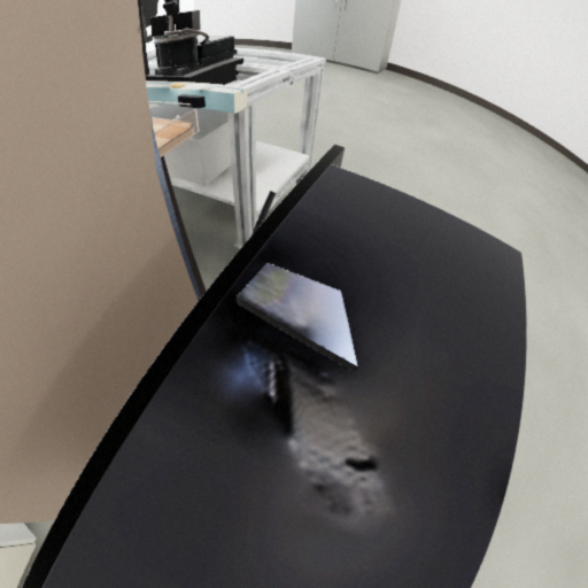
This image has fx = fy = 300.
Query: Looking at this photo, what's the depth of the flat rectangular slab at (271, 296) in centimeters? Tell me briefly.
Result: That's 16 centimetres.
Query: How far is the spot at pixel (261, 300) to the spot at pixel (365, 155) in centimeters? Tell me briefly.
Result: About 135 centimetres apart.
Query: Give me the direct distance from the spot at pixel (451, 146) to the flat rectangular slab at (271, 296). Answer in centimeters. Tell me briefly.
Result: Approximately 191 centimetres.
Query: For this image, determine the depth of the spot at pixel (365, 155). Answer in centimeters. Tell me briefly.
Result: Looks like 128 centimetres.
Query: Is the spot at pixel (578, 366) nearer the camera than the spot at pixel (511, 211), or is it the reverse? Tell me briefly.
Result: The spot at pixel (578, 366).
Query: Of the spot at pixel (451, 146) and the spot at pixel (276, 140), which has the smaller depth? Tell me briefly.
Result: The spot at pixel (276, 140) is closer to the camera.
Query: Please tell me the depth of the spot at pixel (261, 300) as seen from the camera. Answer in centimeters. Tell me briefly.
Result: 16 centimetres, roughly.
